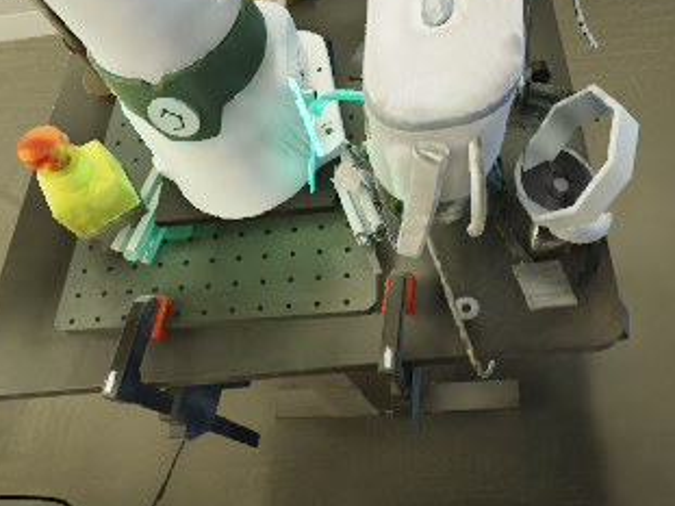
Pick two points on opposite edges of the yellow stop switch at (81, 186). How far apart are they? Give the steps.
Actual size ≈ 7.0 cm
Edges: (54, 214), (112, 156)
Size in the image = √((112 − 54)² + (214 − 156)²) = 82 px
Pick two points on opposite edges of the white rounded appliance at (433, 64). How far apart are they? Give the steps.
Actual size ≈ 8.2 cm
Edges: (364, 47), (518, 86)
Size in the image = √((518 − 364)² + (86 − 47)²) = 159 px
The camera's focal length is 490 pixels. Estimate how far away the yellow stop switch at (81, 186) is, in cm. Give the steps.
Depth = focal length × actual size / size in the image = 490 × 7.0 / 82 = 41.8 cm
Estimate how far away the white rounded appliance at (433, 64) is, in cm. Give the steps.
Depth = focal length × actual size / size in the image = 490 × 8.2 / 159 = 25.3 cm
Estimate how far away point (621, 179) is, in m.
0.296
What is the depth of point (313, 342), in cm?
42.7
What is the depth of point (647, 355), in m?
1.267
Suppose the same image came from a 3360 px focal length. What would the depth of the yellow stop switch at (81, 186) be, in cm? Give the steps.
Depth = focal length × actual size / size in the image = 3360 × 7.0 / 82 = 286.8 cm
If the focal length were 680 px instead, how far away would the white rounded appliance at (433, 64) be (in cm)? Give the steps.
Depth = focal length × actual size / size in the image = 680 × 8.2 / 159 = 35.1 cm
